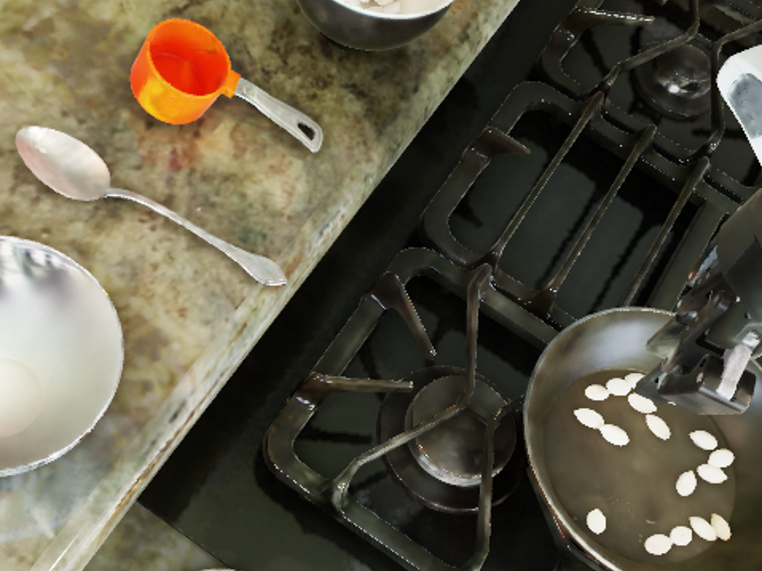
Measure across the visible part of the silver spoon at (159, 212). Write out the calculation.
Actual size ≈ 17.0 cm
Endpoints: (16, 140), (283, 274)
Size in the image = √((283 − 16)² + (274 − 140)²) = 299 px
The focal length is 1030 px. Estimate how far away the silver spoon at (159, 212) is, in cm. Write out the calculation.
Distance = focal length × actual size / size in the image = 1030 × 17.0 / 299 = 58.6 cm
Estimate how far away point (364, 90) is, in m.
0.661
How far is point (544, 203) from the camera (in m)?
0.862
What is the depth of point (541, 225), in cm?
85.1
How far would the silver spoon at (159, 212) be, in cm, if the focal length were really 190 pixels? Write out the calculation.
Distance = focal length × actual size / size in the image = 190 × 17.0 / 299 = 10.8 cm
